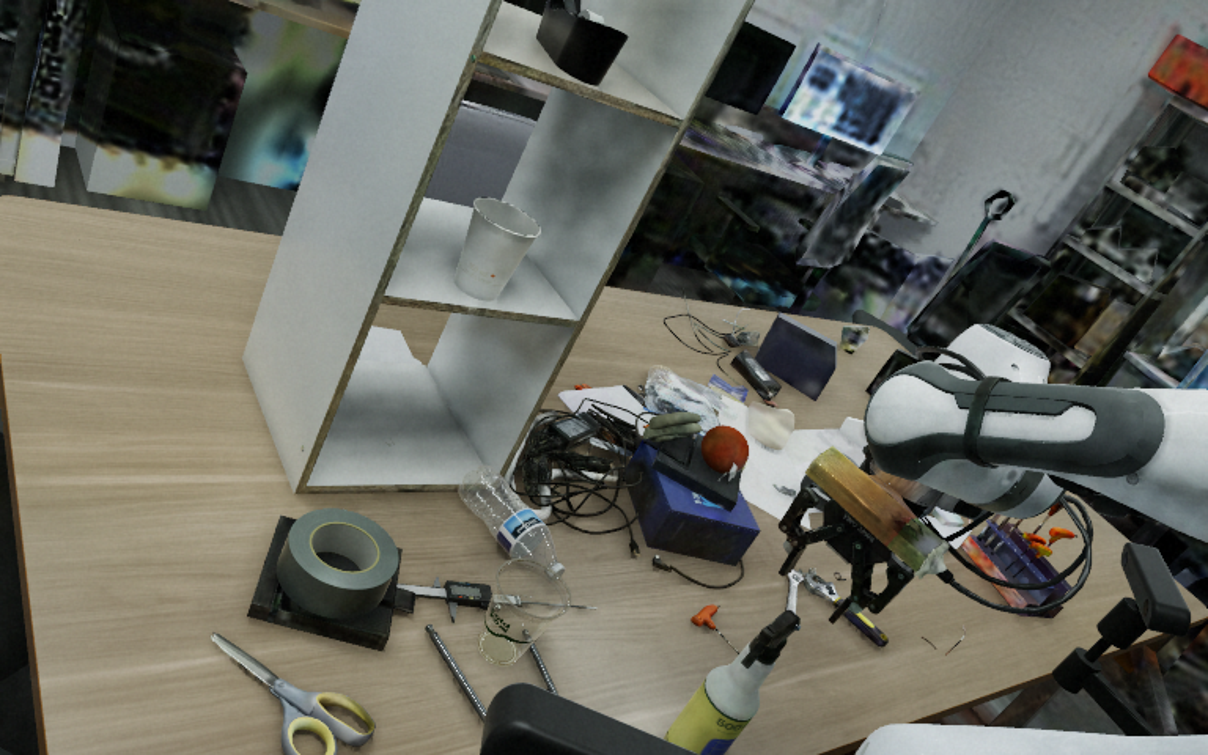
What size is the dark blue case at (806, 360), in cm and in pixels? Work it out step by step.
Physical span ≈ 18.6 cm
Opposite edges: (764, 337), (831, 375)
Span in pixels = √((831 - 764)² + (375 - 337)²) = 77 px
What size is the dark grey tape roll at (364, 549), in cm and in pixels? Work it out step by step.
Physical span ≈ 12.5 cm
Opposite edges: (284, 543), (389, 585)
Span in pixels = √((389 - 284)² + (585 - 543)²) = 113 px
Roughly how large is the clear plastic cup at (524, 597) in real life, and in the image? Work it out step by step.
Physical span ≈ 12.5 cm
Opposite edges: (478, 642), (553, 569)
Span in pixels = √((553 - 478)² + (642 - 569)²) = 105 px
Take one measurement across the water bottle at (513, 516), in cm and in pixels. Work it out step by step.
Physical span ≈ 6.3 cm
Opposite edges: (492, 535), (526, 506)
Span in pixels = √((526 - 492)² + (535 - 506)²) = 45 px
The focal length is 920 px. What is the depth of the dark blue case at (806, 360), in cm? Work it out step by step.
Distance = focal length × physical span / span in pixels = 920 × 18.6 / 77 = 222.2 cm
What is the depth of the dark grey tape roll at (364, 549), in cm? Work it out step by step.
Distance = focal length × physical span / span in pixels = 920 × 12.5 / 113 = 101.8 cm
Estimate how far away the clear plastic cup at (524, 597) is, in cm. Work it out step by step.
Distance = focal length × physical span / span in pixels = 920 × 12.5 / 105 = 109.5 cm
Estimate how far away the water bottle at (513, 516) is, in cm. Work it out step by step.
Distance = focal length × physical span / span in pixels = 920 × 6.3 / 45 = 128.8 cm
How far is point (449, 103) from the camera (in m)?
0.949
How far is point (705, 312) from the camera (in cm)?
243.8
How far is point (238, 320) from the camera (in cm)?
144.9
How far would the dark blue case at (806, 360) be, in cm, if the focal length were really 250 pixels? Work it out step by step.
Distance = focal length × physical span / span in pixels = 250 × 18.6 / 77 = 60.4 cm
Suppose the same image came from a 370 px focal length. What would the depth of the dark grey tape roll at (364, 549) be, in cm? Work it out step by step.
Distance = focal length × physical span / span in pixels = 370 × 12.5 / 113 = 40.9 cm
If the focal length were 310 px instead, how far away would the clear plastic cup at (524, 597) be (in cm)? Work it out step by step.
Distance = focal length × physical span / span in pixels = 310 × 12.5 / 105 = 36.9 cm
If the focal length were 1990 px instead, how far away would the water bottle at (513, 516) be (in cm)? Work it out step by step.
Distance = focal length × physical span / span in pixels = 1990 × 6.3 / 45 = 278.6 cm
